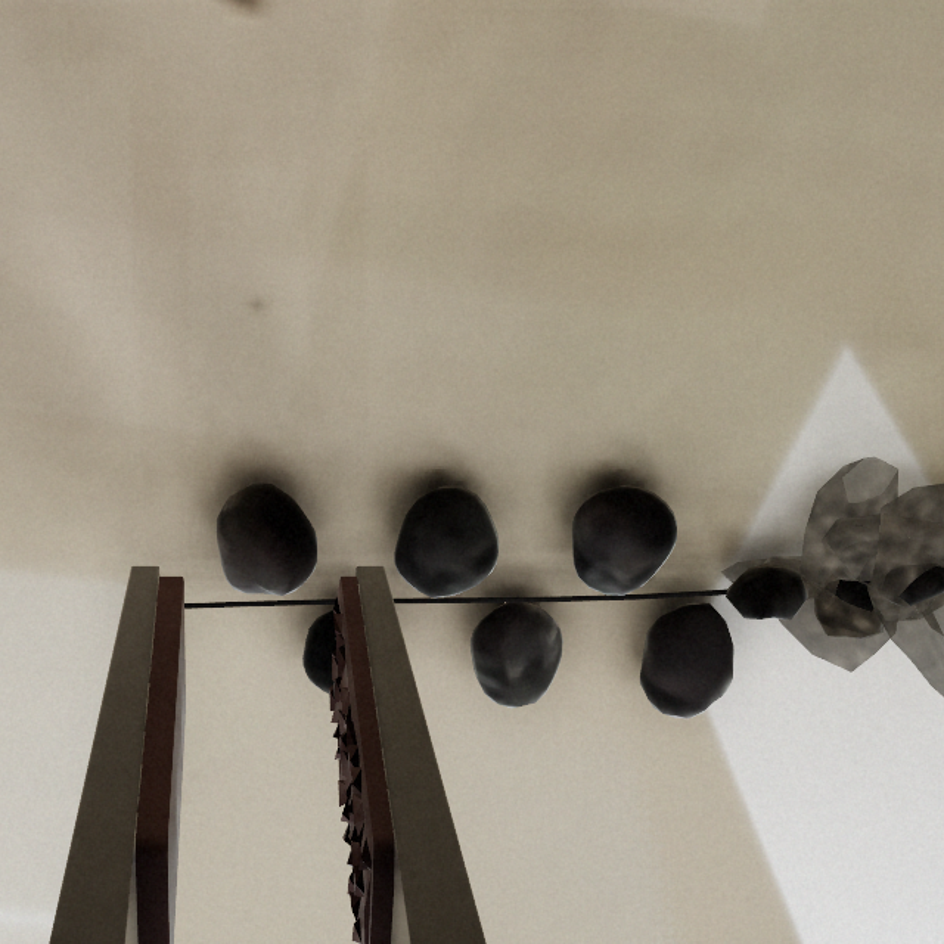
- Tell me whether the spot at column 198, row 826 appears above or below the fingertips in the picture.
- In the picture, the spot at column 198, row 826 is below the fingertips.
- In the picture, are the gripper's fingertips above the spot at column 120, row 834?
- Yes.
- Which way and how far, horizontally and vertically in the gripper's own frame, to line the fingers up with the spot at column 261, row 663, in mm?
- The alignment correction needed for the spot at column 261, row 663 in the gripper's frame is 1 mm to the right and 18 mm down.
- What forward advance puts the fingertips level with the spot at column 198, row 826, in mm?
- Approx. 37 mm.
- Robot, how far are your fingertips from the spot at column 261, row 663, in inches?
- My estimate: 1.2 in.
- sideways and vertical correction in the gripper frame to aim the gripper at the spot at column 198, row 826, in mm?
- Move the gripper 9 mm to the left and 55 mm down.
